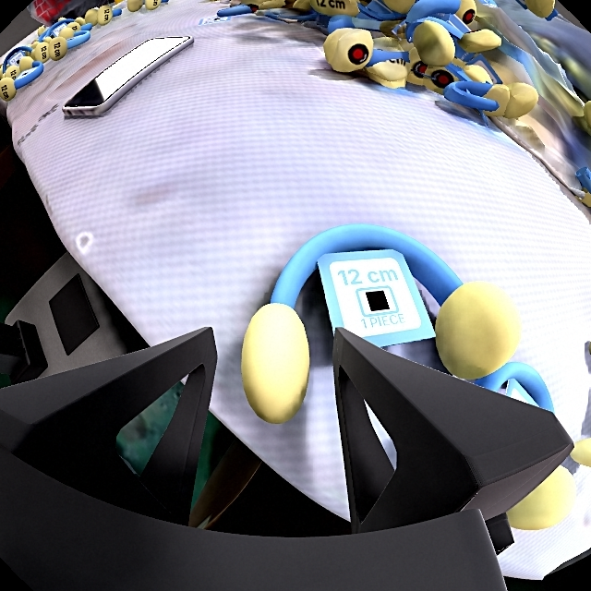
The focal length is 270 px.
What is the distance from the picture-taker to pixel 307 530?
56.2 centimetres

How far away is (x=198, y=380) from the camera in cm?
8.2

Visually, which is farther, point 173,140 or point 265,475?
point 265,475

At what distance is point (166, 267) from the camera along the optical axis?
0.13 meters

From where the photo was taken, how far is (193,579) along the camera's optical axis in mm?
11

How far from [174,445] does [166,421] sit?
82.5 cm

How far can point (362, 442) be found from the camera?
6.8cm

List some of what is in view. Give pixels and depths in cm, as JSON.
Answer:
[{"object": "black smartphone", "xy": [90, 103], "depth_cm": 15.6}, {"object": "blue curved band", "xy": [353, 265], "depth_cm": 11.6}]

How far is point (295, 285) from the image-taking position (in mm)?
106

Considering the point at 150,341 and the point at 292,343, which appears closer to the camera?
the point at 292,343

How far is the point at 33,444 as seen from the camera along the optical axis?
0.02 metres

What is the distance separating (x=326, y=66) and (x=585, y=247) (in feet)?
1.05

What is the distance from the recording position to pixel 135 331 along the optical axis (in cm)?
72.3

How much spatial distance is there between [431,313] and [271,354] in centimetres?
9.9

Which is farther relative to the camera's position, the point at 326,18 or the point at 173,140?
the point at 326,18

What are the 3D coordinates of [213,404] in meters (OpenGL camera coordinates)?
(-0.037, -0.050, -0.114)

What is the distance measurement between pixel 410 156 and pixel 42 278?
102.4 centimetres

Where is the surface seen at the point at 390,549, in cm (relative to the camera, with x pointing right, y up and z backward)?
(0.7, -2.0, -1.4)
